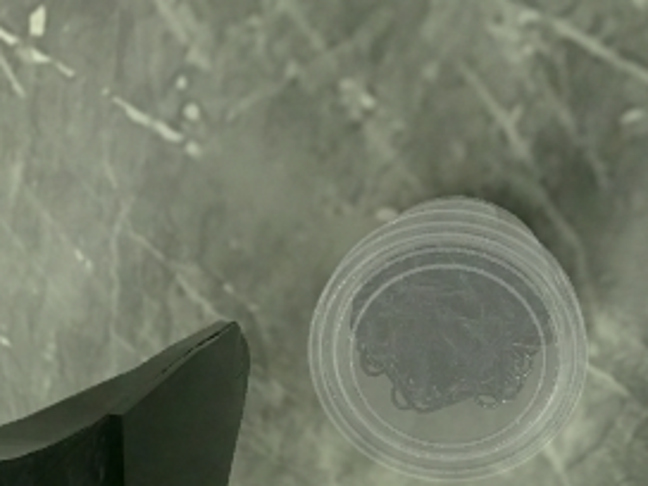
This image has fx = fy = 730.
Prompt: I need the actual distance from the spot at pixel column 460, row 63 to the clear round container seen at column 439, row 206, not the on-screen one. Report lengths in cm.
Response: About 4.0 cm.

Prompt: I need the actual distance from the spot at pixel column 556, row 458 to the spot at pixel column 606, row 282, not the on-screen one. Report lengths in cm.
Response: About 5.8 cm.

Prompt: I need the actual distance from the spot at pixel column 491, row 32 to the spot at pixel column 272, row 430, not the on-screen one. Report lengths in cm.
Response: About 13.5 cm.

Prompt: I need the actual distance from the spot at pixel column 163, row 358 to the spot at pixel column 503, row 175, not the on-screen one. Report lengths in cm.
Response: About 10.8 cm.

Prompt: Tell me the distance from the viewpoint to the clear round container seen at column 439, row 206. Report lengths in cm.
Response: About 17.7 cm.

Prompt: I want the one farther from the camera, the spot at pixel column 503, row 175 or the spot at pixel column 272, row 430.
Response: The spot at pixel column 272, row 430.

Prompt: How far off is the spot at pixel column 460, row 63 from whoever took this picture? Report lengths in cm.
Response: About 18.6 cm.

